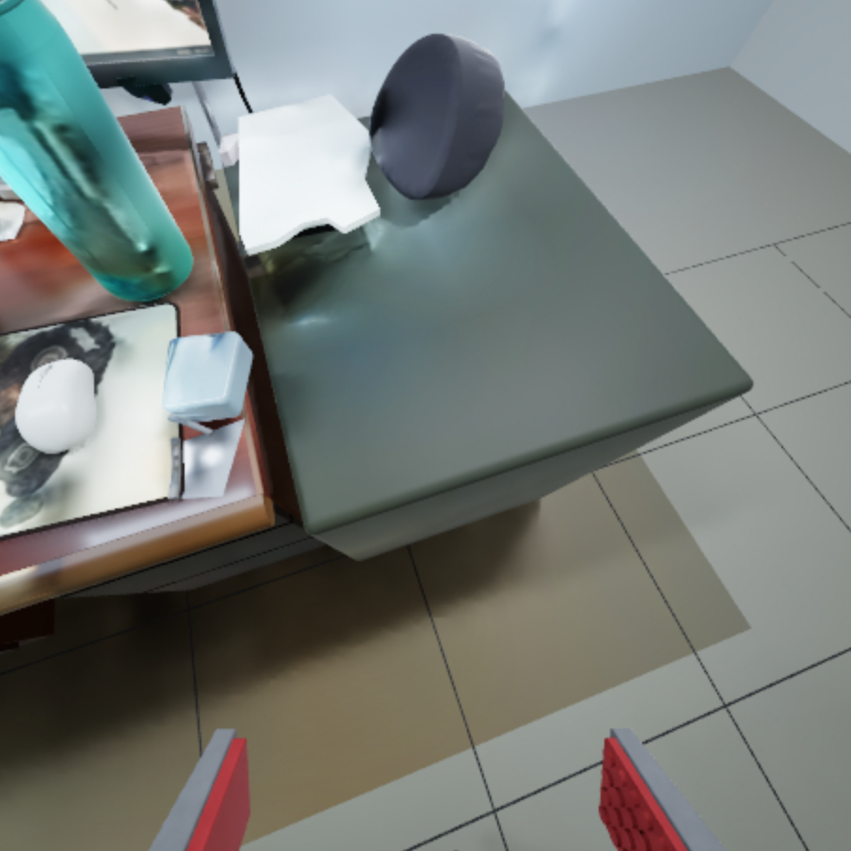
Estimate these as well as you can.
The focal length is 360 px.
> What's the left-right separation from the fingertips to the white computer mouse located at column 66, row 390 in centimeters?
Approximately 31.7 centimeters to the left.
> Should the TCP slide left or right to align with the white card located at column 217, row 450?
That's left.
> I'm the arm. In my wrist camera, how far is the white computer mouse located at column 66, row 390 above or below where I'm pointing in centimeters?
That's 8.3 centimeters up, gripper frame.
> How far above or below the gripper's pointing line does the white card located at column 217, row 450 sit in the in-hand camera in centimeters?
It's 2.4 centimeters up.
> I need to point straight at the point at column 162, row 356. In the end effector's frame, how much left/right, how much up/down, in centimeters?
The in-plane displacement from the gripper axis to the point at column 162, row 356 amounts to 25.4 centimeters to the left and 11.8 centimeters up.
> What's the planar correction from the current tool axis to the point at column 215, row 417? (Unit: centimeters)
It's 17.7 centimeters to the left and 5.6 centimeters up in the gripper's frame.
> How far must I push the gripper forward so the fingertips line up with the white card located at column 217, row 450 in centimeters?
25.7 centimeters from the fingertips.
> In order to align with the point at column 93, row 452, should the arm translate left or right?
That's left.
